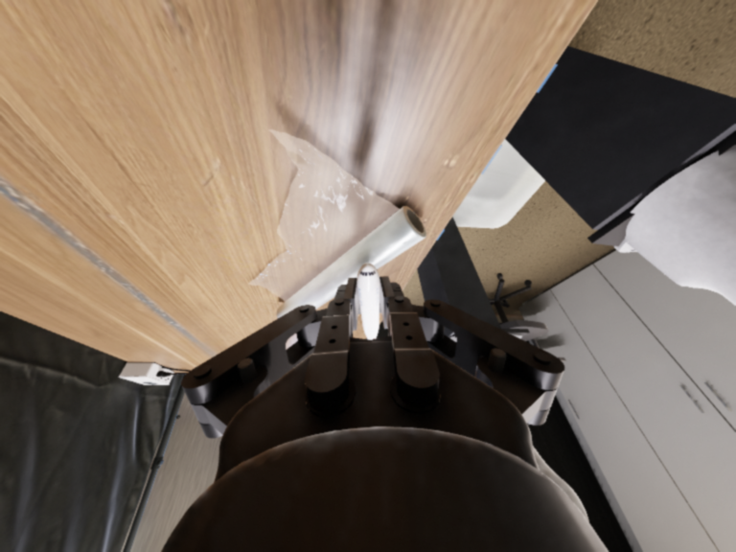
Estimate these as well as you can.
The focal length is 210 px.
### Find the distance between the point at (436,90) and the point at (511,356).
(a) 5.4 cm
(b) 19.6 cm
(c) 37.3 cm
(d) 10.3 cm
(b)

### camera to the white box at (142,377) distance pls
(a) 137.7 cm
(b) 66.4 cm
(b)

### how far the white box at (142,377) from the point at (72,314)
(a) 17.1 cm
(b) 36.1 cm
(b)

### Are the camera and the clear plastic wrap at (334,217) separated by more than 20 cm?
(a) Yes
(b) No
(a)

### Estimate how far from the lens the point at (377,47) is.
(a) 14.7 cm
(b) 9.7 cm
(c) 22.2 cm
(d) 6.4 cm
(a)

